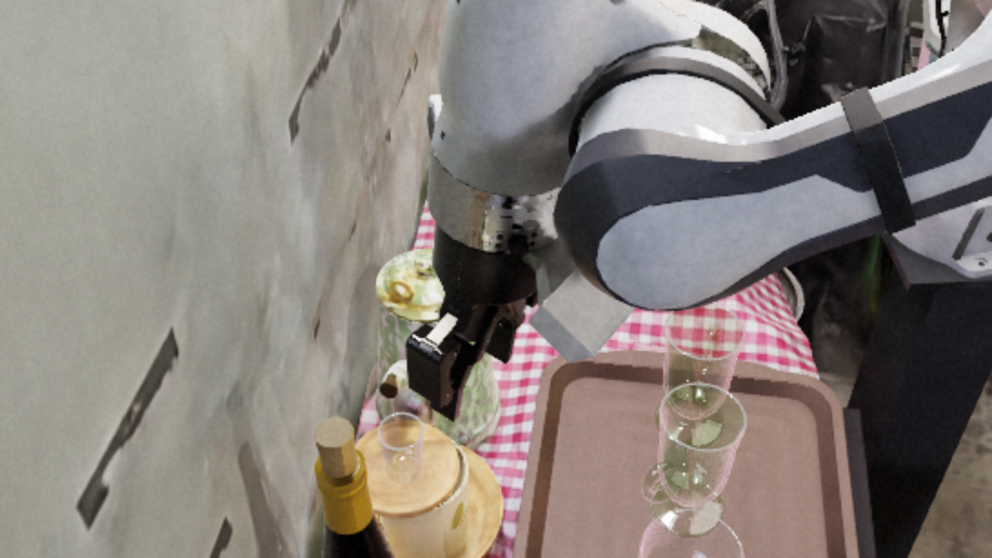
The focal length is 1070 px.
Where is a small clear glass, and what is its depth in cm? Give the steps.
Pixel: (400, 444)
Endpoints: (400, 412), (400, 483)
Size in the image = 483 − 412 = 71 px
Physical size ≈ 6.1 cm
Distance = focal length × physical size ÷ size in the image = 1070 × 6.1 ÷ 71 = 91.9 cm
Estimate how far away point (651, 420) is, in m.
1.096
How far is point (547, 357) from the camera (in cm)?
116.5
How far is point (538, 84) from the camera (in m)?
0.537
